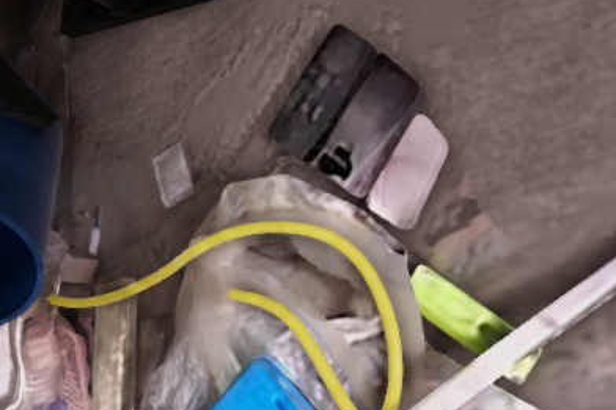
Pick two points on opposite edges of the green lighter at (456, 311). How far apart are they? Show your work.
True size ≈ 2.2 cm
Opposite edges: (442, 331), (468, 295)
Size in pixels = √((468 - 442)² + (331 - 295)²) = 44 px
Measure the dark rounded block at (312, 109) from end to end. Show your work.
True size ≈ 8.3 cm
Opposite edges: (288, 153), (356, 33)
Size in pixels = √((356 - 288)² + (153 - 33)²) = 138 px
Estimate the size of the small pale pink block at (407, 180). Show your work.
True size ≈ 5.5 cm
Opposite edges: (385, 219), (438, 129)
Size in pixels = √((438 - 385)² + (219 - 129)²) = 104 px
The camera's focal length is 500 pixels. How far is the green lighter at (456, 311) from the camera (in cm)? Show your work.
Distance = focal length · true size / size in pixels = 500 · 2.2 / 44 = 25.0 cm
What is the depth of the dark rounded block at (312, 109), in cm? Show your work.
Distance = focal length · true size / size in pixels = 500 · 8.3 / 138 = 30.1 cm
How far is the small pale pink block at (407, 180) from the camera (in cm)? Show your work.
Distance = focal length · true size / size in pixels = 500 · 5.5 / 104 = 26.4 cm
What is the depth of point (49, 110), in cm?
25.5
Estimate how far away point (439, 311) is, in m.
0.259
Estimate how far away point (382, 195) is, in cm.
27.9
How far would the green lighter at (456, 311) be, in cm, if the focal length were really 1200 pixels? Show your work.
Distance = focal length · true size / size in pixels = 1200 · 2.2 / 44 = 60.0 cm
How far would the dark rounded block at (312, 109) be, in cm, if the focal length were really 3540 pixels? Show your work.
Distance = focal length · true size / size in pixels = 3540 · 8.3 / 138 = 212.9 cm
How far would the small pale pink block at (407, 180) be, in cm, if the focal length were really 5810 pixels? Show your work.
Distance = focal length · true size / size in pixels = 5810 · 5.5 / 104 = 307.3 cm
